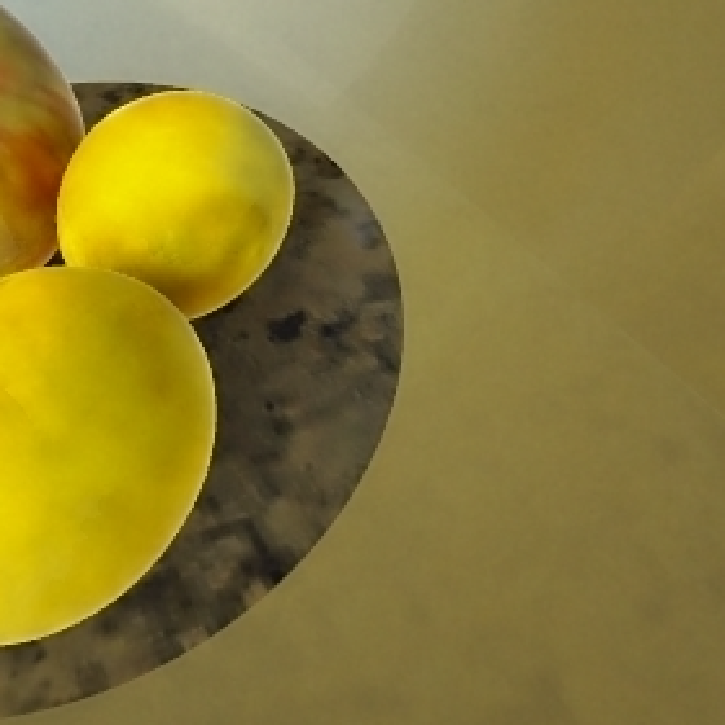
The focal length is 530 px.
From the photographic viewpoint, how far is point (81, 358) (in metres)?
0.067

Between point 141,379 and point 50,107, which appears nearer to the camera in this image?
point 141,379

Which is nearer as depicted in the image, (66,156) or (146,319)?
(146,319)

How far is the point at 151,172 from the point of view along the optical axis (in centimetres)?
9.6

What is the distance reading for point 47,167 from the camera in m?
0.100

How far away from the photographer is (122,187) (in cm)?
9.5

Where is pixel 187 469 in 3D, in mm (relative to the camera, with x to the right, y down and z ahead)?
(-31, 16, 81)

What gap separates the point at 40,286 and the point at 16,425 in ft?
0.082

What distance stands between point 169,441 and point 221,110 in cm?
7.7

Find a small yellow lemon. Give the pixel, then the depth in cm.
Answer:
(213,216), 10.2 cm

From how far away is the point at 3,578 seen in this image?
61 millimetres

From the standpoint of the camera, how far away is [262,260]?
12.0 centimetres

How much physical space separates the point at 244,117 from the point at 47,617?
0.101 metres

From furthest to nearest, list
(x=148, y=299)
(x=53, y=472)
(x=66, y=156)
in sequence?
(x=66, y=156), (x=148, y=299), (x=53, y=472)

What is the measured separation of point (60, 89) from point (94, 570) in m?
0.105

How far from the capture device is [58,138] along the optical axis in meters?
0.101

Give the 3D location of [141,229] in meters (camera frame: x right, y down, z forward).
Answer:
(-0.049, -0.028, 0.097)

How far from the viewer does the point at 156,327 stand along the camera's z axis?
3.19 inches
